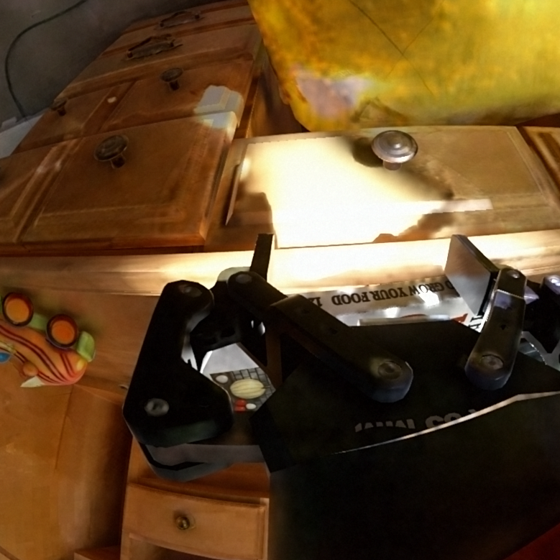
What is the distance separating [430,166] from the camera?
217 mm

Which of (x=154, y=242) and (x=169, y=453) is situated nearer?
(x=169, y=453)

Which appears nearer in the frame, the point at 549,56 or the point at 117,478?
the point at 549,56

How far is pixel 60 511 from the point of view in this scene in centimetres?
40.3

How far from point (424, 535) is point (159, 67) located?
1.738 ft

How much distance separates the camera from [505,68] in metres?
0.242

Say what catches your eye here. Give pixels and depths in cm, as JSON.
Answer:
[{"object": "orange toy car", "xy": [15, 315], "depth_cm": 22.4}]

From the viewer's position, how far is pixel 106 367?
1.353ft

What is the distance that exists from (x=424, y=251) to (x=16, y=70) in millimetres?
1192

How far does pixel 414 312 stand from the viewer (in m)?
0.150

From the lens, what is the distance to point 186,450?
0.241 feet

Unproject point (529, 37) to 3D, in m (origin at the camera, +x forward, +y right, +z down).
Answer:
(0.205, 0.233, -0.212)

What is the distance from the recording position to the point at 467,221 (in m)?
0.196

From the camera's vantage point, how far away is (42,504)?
0.370 metres

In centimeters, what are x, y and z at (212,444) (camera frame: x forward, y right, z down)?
(7.2, -1.5, 3.7)

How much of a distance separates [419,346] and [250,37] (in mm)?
499

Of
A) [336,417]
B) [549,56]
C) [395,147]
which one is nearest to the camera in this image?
[336,417]

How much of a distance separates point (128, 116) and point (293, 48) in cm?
19.5
